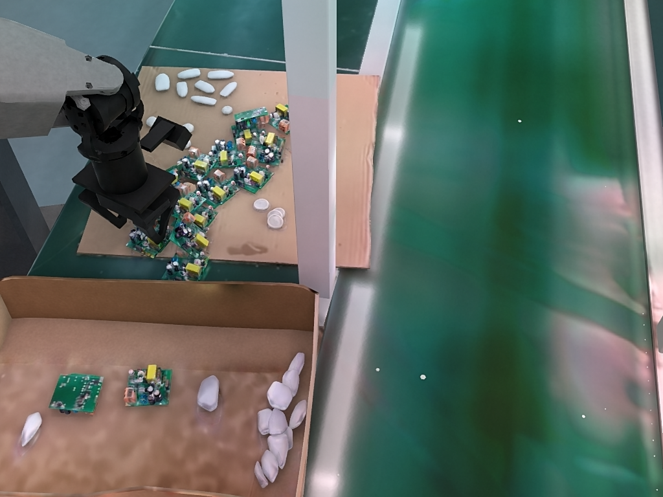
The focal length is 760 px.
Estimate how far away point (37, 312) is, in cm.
90.3
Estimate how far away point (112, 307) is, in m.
0.892
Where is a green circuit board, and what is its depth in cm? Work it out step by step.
Location: (195, 239)
Edges: (175, 223), (207, 246)
Span in pixels = √((207 − 175)² + (246 − 223)²) = 39 px
Actual span ≈ 4.8 cm
Depth = focal length × actual span / span in pixels = 760 × 4.8 / 39 = 93.5 cm
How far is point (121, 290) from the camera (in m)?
0.872
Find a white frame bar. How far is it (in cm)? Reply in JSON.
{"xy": [311, 215], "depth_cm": 80.6}
